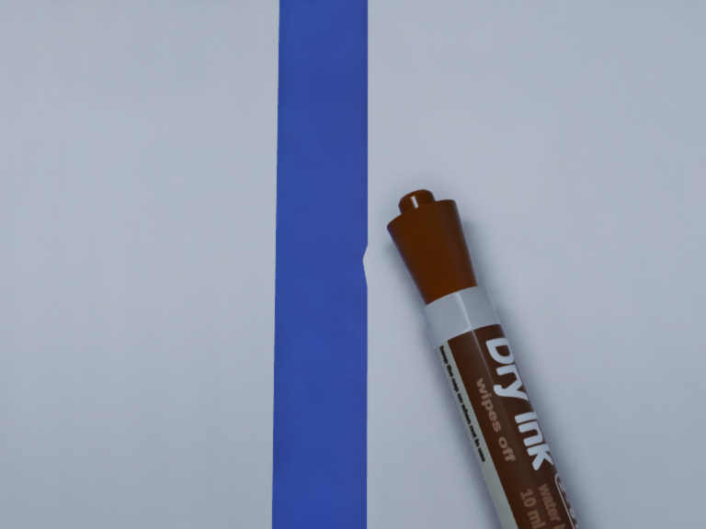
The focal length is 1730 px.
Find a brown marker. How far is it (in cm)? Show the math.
Pixel: (483, 355)
Edges: (465, 430), (532, 404)
Apparent size = sqrt((532 - 465)^2 + (430 - 404)^2) = 72 px
Actual size: about 1.7 cm
Distance = focal length * actual size / apparent size = 1730 * 1.7 / 72 = 40.8 cm
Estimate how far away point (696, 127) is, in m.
0.445
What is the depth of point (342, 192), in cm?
44.7
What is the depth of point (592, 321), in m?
0.435
